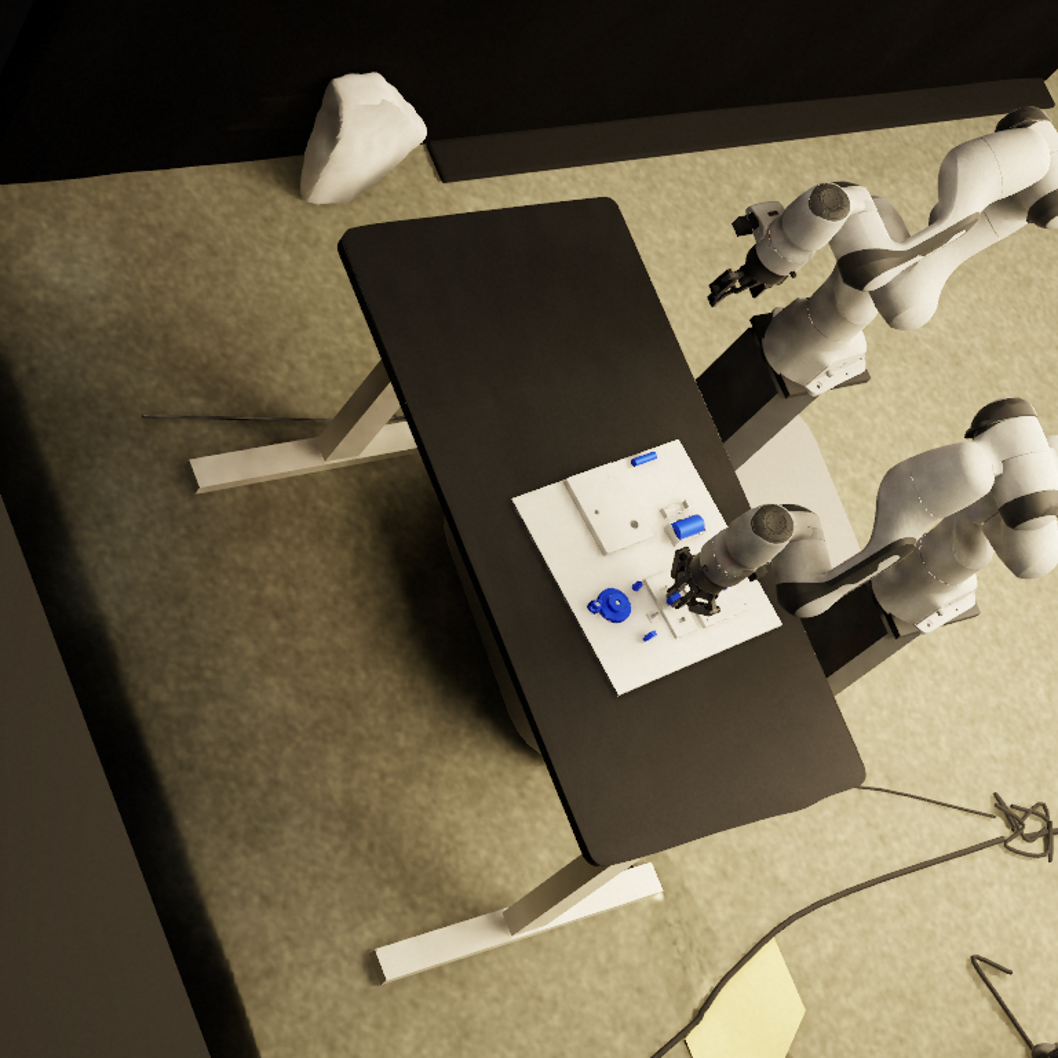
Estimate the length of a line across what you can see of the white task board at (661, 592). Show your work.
Physical span ≈ 38.2 cm
Opposite edges: (594, 468), (699, 660)
Span in the image = √((699 − 594)² + (660 − 468)²) = 219 px
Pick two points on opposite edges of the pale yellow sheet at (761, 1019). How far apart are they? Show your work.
Physical span ≈ 18.1 cm
Opposite edges: (721, 989), (791, 1042)
Span in the image = √((791 − 721)² + (1042 − 989)²) = 88 px
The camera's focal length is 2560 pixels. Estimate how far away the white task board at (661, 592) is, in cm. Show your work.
Depth = focal length × physical span ÷ span in the image = 2560 × 38.2 ÷ 219 = 446.5 cm
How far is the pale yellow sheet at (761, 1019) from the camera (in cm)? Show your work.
Depth = focal length × physical span ÷ span in the image = 2560 × 18.1 ÷ 88 = 526.5 cm
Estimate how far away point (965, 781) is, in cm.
564.5
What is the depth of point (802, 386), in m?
4.782
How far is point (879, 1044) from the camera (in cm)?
523.6
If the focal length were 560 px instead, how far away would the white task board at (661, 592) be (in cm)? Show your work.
Depth = focal length × physical span ÷ span in the image = 560 × 38.2 ÷ 219 = 97.7 cm
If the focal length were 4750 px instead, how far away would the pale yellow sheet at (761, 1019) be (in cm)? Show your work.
Depth = focal length × physical span ÷ span in the image = 4750 × 18.1 ÷ 88 = 977.0 cm
